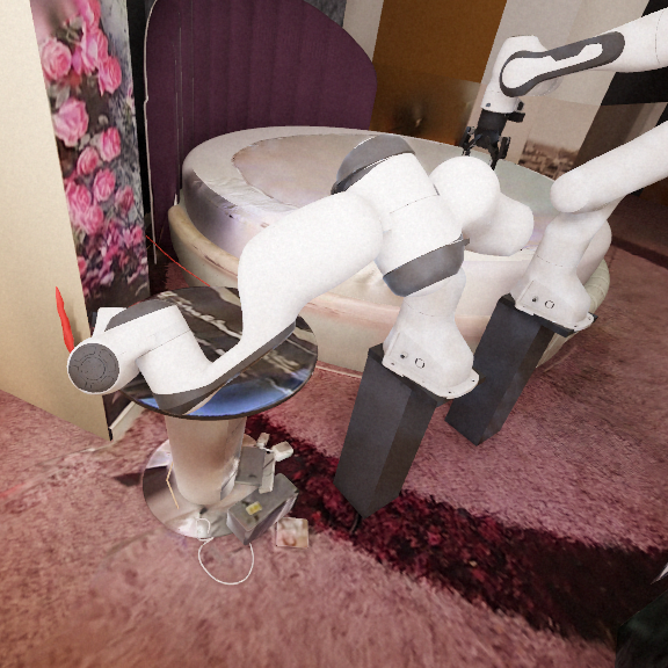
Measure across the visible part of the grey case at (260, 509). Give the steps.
Physical span ≈ 20.8 cm
Edge pixels: (232, 531), (293, 484)
Span in pixels = √((293 - 232)² + (531 - 484)²) = 77 px
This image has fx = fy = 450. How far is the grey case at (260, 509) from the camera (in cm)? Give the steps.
Distance from the camera = focal length × physical span / span in pixels = 450 × 20.8 / 77 = 121.6 cm
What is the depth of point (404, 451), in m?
1.17
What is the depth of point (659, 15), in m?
0.92
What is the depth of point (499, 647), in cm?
104.8
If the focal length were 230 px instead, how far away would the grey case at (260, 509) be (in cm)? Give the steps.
Distance from the camera = focal length × physical span / span in pixels = 230 × 20.8 / 77 = 62.1 cm
